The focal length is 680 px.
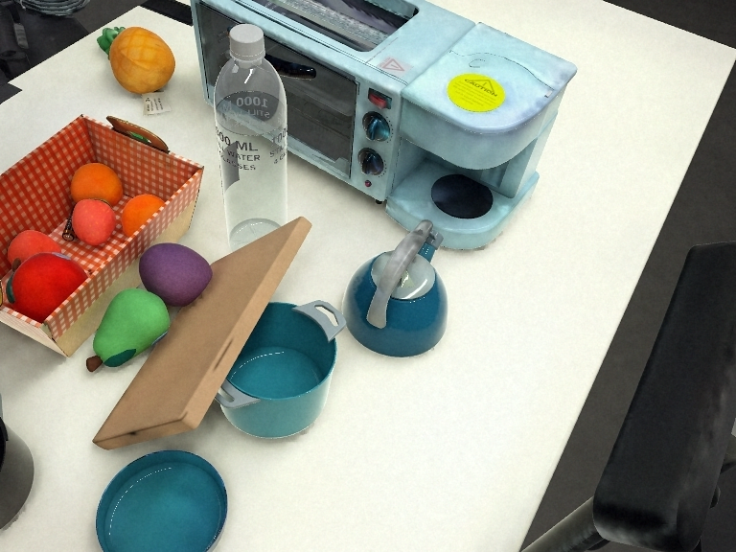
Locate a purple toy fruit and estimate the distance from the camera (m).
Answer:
(172, 285), 0.722 m

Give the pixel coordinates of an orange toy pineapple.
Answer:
[131,48]

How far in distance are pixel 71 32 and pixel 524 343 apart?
3.045 ft

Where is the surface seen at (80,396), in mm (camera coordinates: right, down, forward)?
(-298, 125, 700)

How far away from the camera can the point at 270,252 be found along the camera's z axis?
0.687 metres

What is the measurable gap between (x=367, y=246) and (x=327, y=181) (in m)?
0.127

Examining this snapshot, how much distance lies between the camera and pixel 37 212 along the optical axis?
0.794 meters

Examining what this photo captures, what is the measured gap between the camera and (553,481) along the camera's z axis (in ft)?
4.922

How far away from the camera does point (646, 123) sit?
1.079 m

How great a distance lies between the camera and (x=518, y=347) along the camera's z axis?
0.788 meters

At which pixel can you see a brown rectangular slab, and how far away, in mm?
[195, 356], 622 mm

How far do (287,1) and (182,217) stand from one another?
0.311 metres

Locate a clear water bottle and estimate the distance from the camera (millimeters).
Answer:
[244,150], 683 millimeters

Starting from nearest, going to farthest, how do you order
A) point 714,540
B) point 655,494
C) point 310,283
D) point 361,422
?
point 655,494
point 361,422
point 310,283
point 714,540

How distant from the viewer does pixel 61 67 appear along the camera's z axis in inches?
40.61

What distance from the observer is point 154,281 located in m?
0.723

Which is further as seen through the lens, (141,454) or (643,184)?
(643,184)

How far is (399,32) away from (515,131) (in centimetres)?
19.5

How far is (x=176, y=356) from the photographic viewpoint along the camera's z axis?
2.173ft

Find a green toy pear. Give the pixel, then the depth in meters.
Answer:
[117,333], 0.697 meters

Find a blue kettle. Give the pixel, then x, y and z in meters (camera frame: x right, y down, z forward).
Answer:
[426,325], at (0.064, 0.054, 0.739)

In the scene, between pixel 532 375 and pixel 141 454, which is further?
pixel 532 375

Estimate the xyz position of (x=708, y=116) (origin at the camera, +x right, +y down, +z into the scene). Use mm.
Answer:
(558, -261, 1106)
